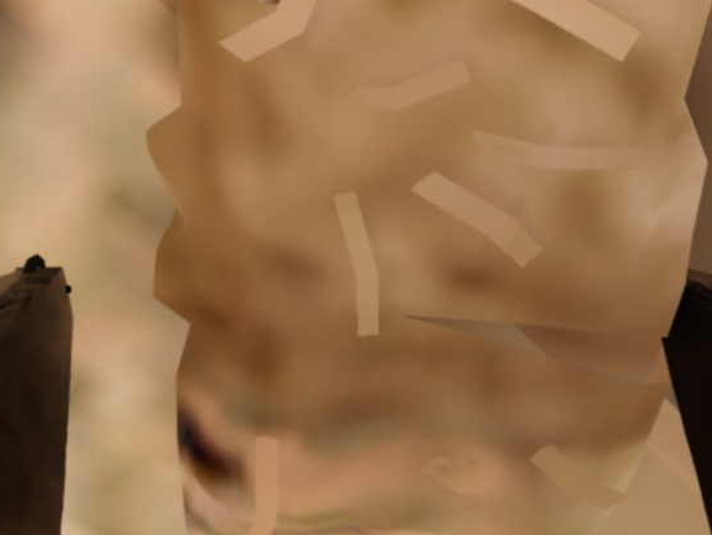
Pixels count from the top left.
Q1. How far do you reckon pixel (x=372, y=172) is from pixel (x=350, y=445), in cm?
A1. Roughly 3 centimeters in a straight line.

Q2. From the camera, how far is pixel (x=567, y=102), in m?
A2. 0.09 meters or so.

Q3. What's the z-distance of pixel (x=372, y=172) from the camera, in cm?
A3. Approximately 9 centimeters.

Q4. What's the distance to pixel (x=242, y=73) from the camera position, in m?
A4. About 0.09 meters from the camera.

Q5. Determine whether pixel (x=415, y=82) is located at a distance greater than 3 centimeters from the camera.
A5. Yes

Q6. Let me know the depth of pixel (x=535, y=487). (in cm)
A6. That's 11 centimeters.

